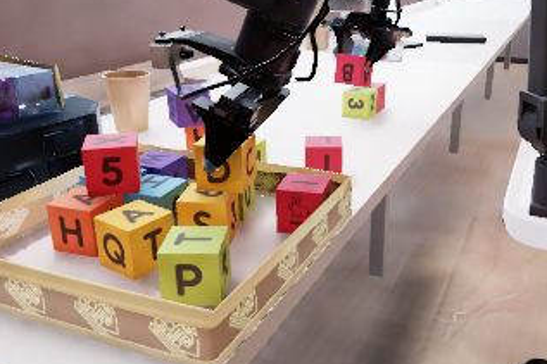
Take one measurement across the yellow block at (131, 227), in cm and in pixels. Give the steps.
Real size ≈ 7.2 cm
Opposite edges: (115, 272), (141, 200)
Size in pixels = √((141 − 115)² + (272 − 200)²) = 77 px
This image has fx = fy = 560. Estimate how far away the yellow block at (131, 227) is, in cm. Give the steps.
Distance = focal length × real size ÷ size in pixels = 560 × 7.2 ÷ 77 = 52.4 cm
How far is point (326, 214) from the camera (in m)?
0.570
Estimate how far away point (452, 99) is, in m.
1.196
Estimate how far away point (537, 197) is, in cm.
65.5
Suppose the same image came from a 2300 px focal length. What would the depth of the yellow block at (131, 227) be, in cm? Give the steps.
Distance = focal length × real size ÷ size in pixels = 2300 × 7.2 ÷ 77 = 215.1 cm
